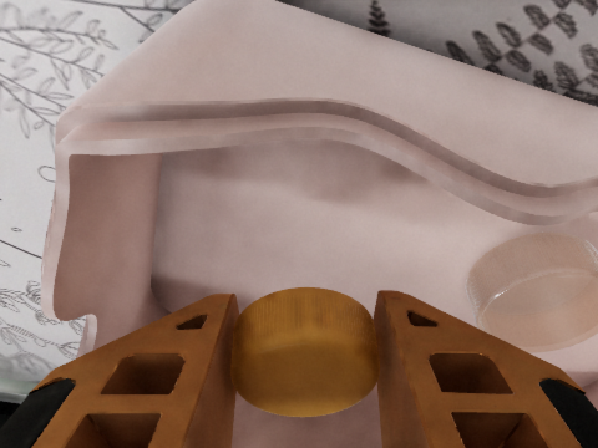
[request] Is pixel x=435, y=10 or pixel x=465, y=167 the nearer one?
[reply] pixel x=465, y=167
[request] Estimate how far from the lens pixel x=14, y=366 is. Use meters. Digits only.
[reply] 0.199
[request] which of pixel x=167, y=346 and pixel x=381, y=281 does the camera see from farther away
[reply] pixel x=381, y=281
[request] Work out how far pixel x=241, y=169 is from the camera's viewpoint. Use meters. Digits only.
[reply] 0.118
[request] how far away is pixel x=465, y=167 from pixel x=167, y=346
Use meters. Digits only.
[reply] 0.056
